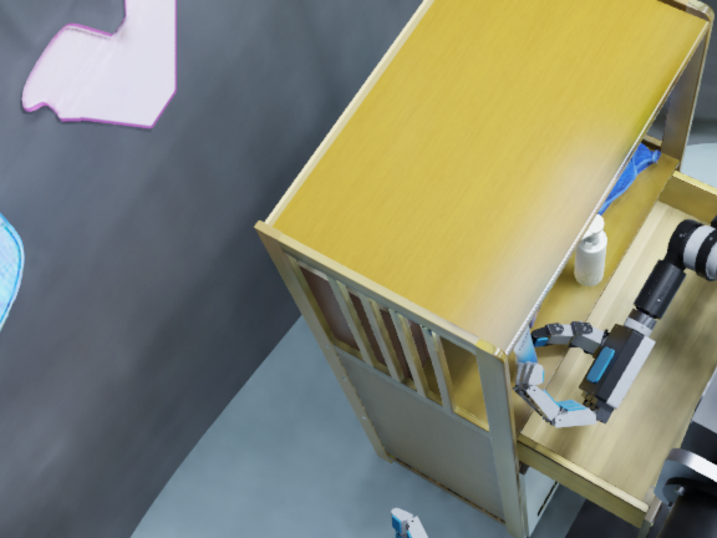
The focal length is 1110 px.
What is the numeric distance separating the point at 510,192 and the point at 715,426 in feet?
1.46

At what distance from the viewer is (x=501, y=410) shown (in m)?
1.52

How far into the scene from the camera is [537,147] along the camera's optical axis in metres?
1.45

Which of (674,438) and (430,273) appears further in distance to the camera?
(674,438)

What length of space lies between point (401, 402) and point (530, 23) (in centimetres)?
67.8

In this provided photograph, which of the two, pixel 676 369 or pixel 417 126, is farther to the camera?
pixel 676 369

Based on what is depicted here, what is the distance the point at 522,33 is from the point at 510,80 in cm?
7.9

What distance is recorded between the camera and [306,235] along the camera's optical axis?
57.05 inches

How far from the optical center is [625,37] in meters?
1.50

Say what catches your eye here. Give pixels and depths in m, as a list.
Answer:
- white pump bottle (594, 255): 1.660 m

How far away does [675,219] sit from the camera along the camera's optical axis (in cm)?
192.2

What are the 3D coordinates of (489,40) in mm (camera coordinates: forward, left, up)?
(1536, -183, 318)

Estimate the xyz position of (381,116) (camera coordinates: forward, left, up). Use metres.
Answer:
(1.510, -0.031, 0.208)

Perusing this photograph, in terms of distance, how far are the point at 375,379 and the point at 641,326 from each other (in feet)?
1.50

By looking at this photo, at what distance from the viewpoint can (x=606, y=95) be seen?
1471mm

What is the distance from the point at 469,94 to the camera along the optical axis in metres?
1.50

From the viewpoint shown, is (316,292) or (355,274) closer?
(355,274)

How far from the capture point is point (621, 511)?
5.560ft
